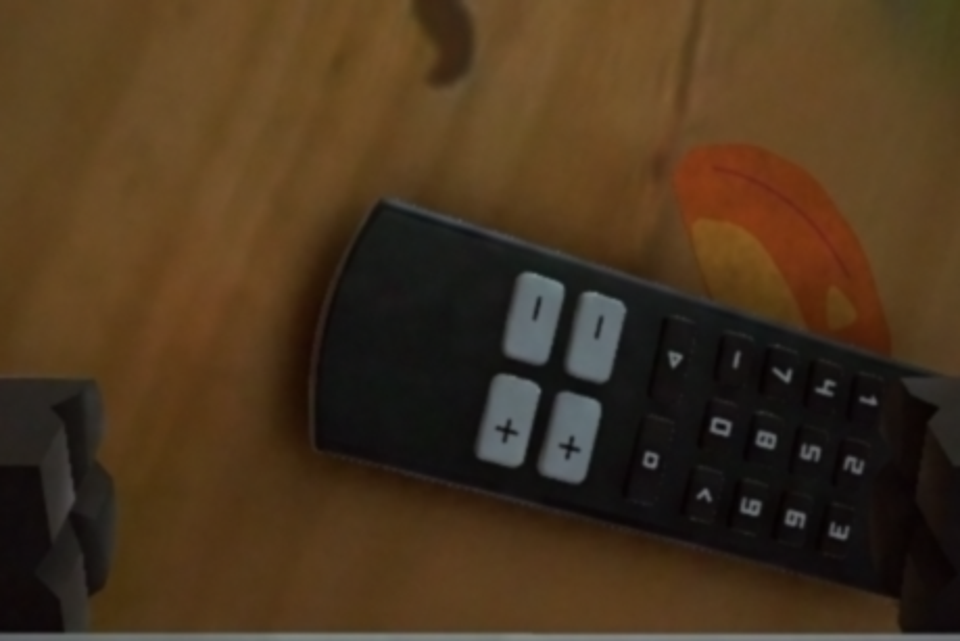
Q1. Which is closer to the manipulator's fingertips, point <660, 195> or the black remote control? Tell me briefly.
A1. It would be the black remote control.

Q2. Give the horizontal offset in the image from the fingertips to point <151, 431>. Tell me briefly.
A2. I'd say 4.7 centimeters left.

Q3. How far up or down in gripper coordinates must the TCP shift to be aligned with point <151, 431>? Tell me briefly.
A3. Shift 3.9 centimeters down.

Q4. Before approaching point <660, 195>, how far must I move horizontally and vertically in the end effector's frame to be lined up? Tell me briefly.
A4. Shift 2.8 centimeters right and 1.9 centimeters down.

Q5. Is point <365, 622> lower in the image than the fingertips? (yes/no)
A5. Yes.

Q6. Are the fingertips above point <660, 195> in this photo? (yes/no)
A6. No.

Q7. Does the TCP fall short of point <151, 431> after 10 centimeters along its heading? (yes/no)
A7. No.

